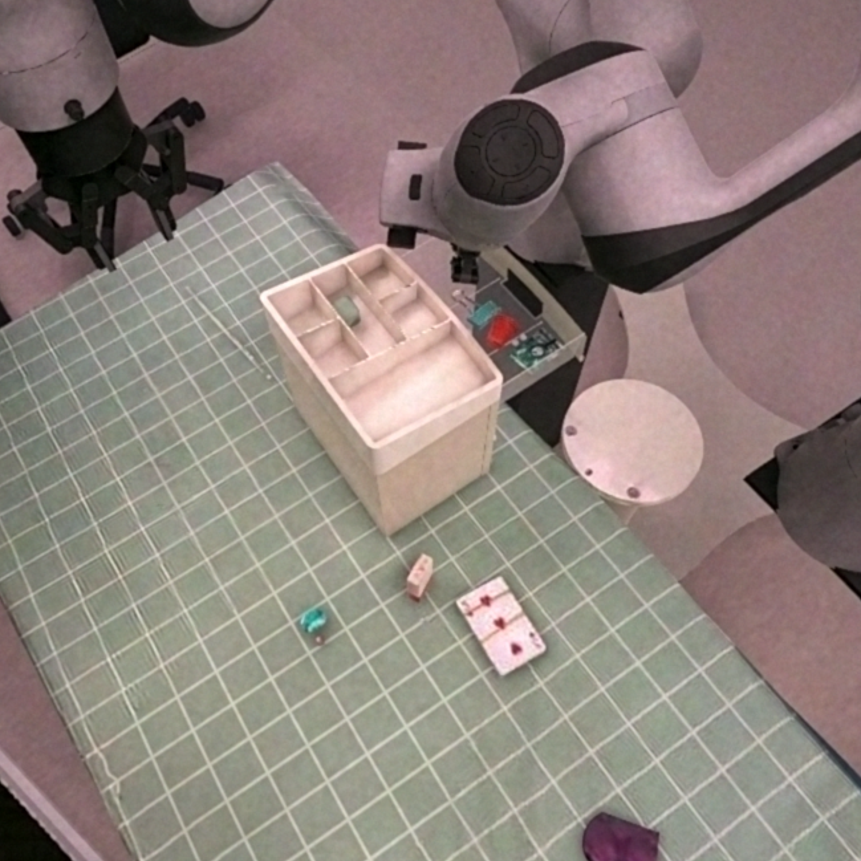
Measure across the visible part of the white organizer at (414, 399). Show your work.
Physical size ≈ 30.8 cm
Edges: (309, 428), (530, 274)
Size in pixels = √((530 − 309)² + (428 − 274)²) = 269 px
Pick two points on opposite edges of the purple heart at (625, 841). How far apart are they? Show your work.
Physical size ≈ 6.8 cm
Edges: (582, 841), (657, 841)
Size in pixels = 657 − 582 = 75 px
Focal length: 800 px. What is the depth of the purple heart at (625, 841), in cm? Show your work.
Depth = focal length × physical size / size in pixels = 800 × 6.8 / 75 = 72.5 cm
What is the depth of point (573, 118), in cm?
52.4
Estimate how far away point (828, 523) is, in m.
0.823
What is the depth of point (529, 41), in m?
0.867
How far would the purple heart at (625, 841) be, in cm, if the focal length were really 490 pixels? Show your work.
Depth = focal length × physical size / size in pixels = 490 × 6.8 / 75 = 44.4 cm
